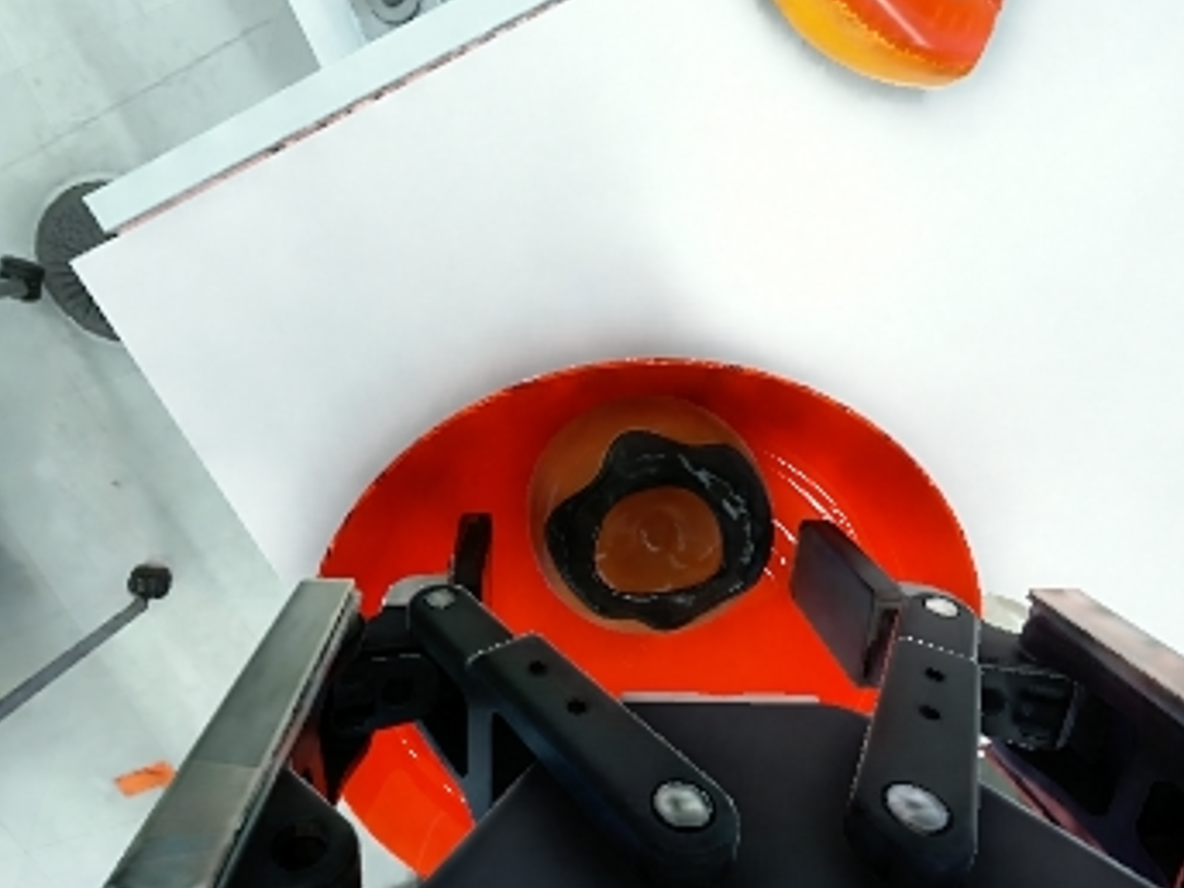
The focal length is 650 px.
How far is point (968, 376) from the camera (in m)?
0.169
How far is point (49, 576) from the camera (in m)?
1.110
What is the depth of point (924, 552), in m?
0.174
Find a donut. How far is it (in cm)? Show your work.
Position in the image: (638, 521)
Edges: (526, 514), (773, 514)
Size in pixels = 773 - 526 = 247 px
True size ≈ 5.8 cm
Depth = focal length * true size / size in pixels = 650 * 5.8 / 247 = 15.3 cm
